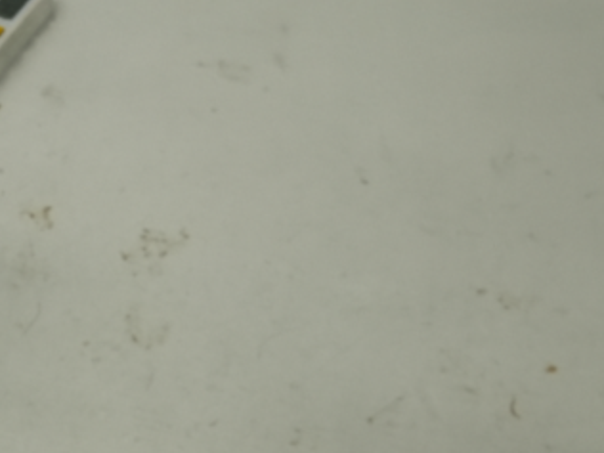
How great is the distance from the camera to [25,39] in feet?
1.453

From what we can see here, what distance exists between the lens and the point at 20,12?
43.5cm

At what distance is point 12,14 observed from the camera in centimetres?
43.3

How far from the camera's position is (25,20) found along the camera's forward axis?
1.427ft

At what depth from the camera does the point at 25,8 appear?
43.8cm
